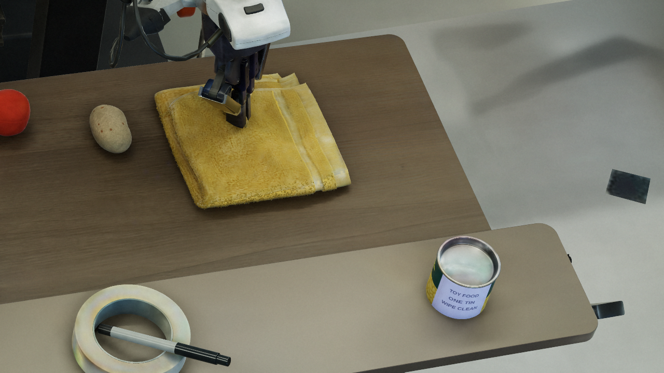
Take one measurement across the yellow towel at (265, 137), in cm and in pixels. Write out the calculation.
Physical size ≈ 18.1 cm
Edges: (171, 152), (329, 128)
Size in the image = √((329 − 171)² + (152 − 128)²) = 160 px
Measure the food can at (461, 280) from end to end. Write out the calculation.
Physical size ≈ 8.6 cm
Edges: (450, 317), (476, 237)
Size in the image = √((476 − 450)² + (317 − 237)²) = 84 px
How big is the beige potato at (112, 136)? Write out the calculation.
Physical size ≈ 5.8 cm
Edges: (101, 105), (118, 153)
Size in the image = √((118 − 101)² + (153 − 105)²) = 51 px
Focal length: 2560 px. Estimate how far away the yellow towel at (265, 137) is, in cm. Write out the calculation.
Depth = focal length × physical size / size in the image = 2560 × 18.1 / 160 = 289.6 cm
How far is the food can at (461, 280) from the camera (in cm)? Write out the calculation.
Depth = focal length × physical size / size in the image = 2560 × 8.6 / 84 = 262.1 cm
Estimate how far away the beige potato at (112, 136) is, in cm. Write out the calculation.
Depth = focal length × physical size / size in the image = 2560 × 5.8 / 51 = 291.1 cm
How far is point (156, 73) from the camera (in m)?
2.922
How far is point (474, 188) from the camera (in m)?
3.849
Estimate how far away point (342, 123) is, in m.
2.926
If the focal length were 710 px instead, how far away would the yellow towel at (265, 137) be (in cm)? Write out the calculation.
Depth = focal length × physical size / size in the image = 710 × 18.1 / 160 = 80.3 cm
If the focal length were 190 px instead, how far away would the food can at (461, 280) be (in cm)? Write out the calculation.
Depth = focal length × physical size / size in the image = 190 × 8.6 / 84 = 19.5 cm
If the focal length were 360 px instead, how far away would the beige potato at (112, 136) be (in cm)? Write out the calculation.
Depth = focal length × physical size / size in the image = 360 × 5.8 / 51 = 40.9 cm
